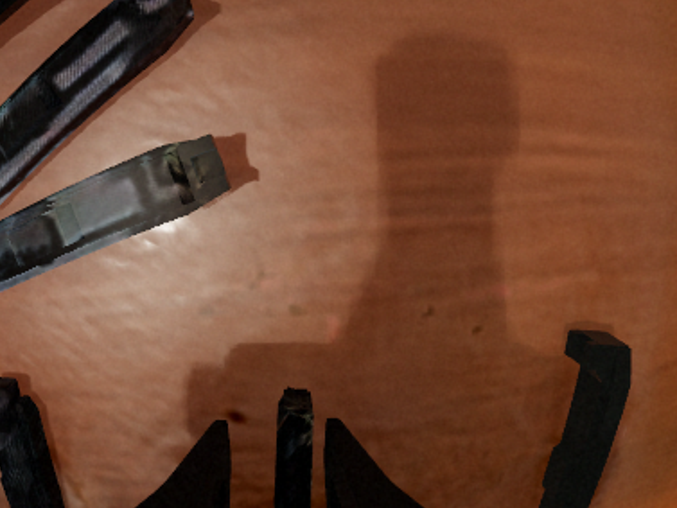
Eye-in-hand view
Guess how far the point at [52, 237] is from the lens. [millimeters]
roughly 84mm
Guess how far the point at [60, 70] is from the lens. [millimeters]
roughly 80mm
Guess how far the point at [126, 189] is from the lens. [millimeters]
roughly 87mm
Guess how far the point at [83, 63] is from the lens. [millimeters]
roughly 81mm
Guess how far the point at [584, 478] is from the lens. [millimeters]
roughly 109mm
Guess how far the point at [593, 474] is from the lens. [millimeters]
roughly 109mm
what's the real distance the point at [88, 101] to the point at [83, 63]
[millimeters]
roughly 8mm
